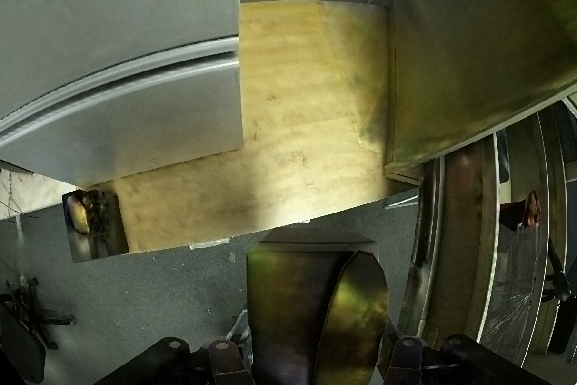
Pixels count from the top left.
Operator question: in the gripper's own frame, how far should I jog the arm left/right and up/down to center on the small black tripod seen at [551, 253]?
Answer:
39.2 cm to the right / 4.0 cm down.
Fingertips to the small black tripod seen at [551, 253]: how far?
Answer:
~41.2 cm.
